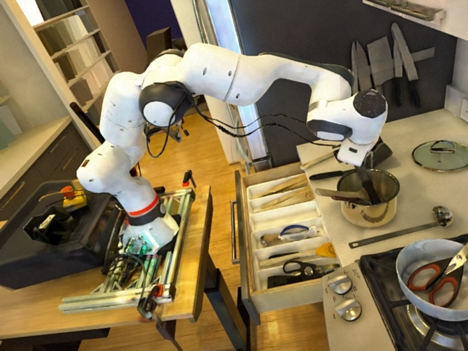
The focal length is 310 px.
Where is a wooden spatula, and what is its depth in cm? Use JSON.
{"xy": [286, 184], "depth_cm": 138.5}
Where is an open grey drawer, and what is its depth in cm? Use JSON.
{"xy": [292, 292], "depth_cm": 94.3}
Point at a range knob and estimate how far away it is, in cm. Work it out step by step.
Location: (345, 310)
Endpoints: (341, 316), (358, 302)
Size in the image = √((358 − 341)² + (316 − 302)²) = 22 px
Real size ≈ 5.4 cm
Distance = focal length × real size ÷ size in the image = 310 × 5.4 ÷ 22 = 76.1 cm
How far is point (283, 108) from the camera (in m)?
1.286
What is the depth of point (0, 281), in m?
1.023
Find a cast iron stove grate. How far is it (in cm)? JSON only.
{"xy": [365, 269], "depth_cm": 78.8}
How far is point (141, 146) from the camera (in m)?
0.915
